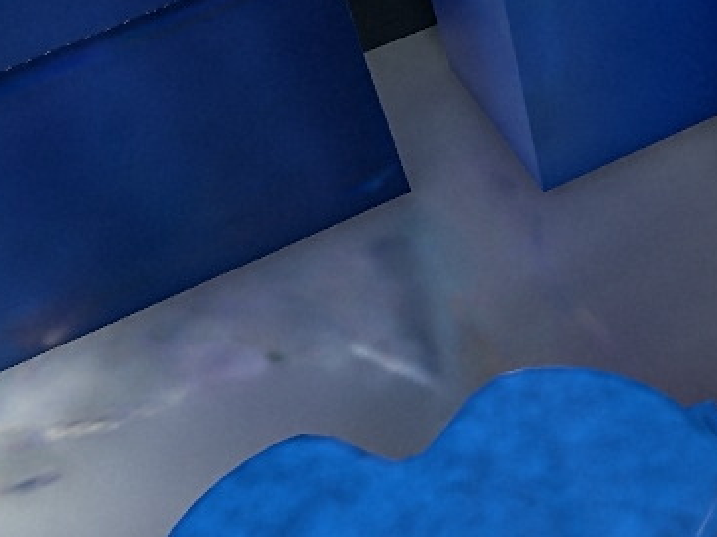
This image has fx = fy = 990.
the point at (x=378, y=472) further from lens than the point at (x=465, y=4)
Answer yes or no.
Answer: no
For this image, determine the depth of the point at (x=328, y=38).
Answer: 50.9 cm
please estimate depth for the point at (x=455, y=113)
Answer: 62.3 cm
camera to the point at (x=467, y=44) distance pls
Answer: 58.0 cm
Roughly how far is the point at (x=328, y=38) from the point at (x=301, y=186) in the actual scene?
Answer: 8.5 cm
